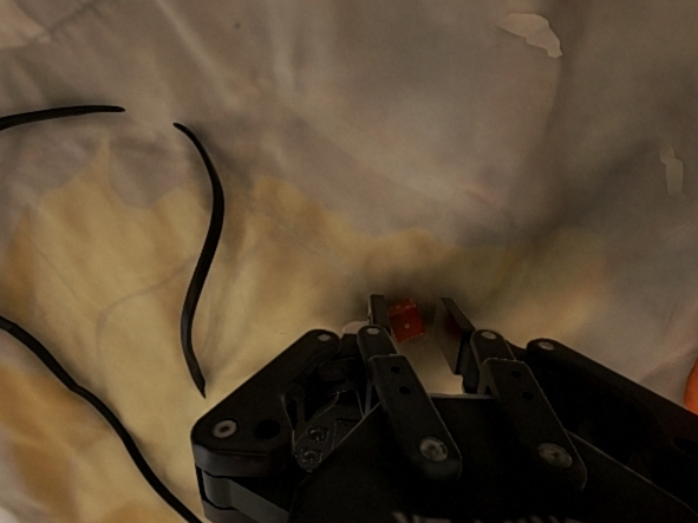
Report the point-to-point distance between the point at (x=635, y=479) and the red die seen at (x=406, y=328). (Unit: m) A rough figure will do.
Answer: Approx. 0.10 m.
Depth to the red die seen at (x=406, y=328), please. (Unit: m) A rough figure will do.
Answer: Approx. 0.16 m.
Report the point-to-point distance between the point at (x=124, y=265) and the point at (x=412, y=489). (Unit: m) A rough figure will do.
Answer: Approx. 0.17 m.
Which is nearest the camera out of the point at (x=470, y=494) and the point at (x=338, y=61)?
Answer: The point at (x=470, y=494).
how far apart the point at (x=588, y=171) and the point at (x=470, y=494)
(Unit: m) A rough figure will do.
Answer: Approx. 0.14 m.
